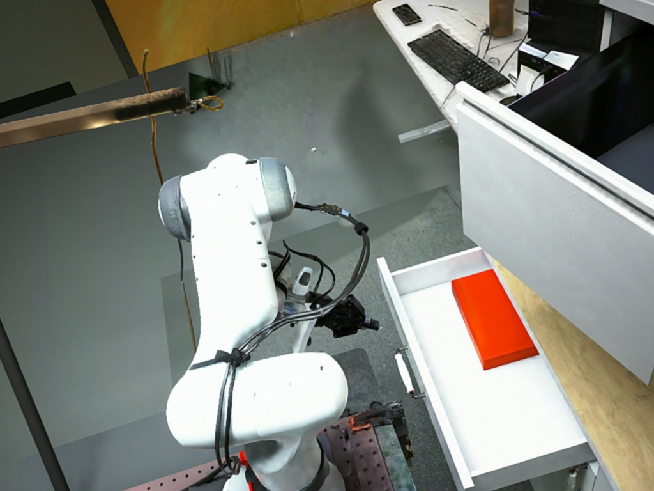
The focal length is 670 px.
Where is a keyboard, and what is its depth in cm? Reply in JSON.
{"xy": [458, 65], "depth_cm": 238.5}
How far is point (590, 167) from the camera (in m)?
0.766
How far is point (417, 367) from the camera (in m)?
1.427
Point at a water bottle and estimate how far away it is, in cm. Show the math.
Pixel: (505, 20)
Edge pixels: (489, 18), (514, 18)
Apparent span = 514 − 489 = 25 px
Physical span ≈ 9.0 cm
Distance from the camera = focal length × physical span ÷ apparent span = 670 × 9.0 ÷ 25 = 241.2 cm
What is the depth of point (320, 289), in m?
2.728
